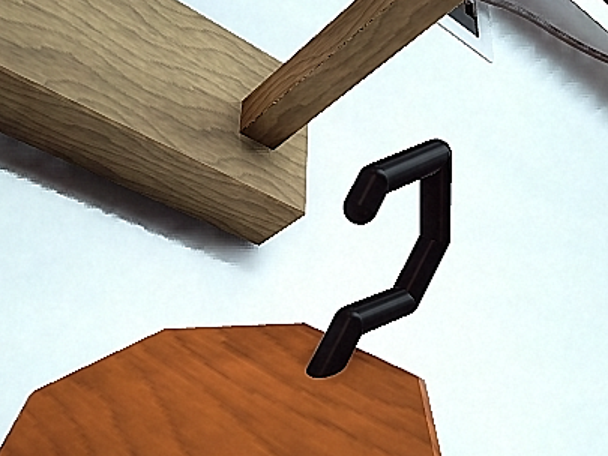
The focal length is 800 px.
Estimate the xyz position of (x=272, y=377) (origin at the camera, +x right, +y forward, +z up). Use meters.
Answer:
(-0.004, 0.103, -0.019)

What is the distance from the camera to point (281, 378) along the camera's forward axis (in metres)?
0.10

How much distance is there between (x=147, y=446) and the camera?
0.09 meters

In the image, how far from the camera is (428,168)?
0.11 m

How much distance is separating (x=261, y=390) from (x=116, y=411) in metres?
0.02

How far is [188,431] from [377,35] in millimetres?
182

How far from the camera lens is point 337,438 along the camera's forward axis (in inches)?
3.59

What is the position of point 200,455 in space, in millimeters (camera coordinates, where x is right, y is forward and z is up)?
(-12, 90, -26)

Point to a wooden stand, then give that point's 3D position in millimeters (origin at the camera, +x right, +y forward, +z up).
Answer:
[218, 140], at (-31, 283, 31)

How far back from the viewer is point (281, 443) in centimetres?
9.1

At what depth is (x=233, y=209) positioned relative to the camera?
0.966 feet

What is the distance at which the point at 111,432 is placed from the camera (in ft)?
0.31

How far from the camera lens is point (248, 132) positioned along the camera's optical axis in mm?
292
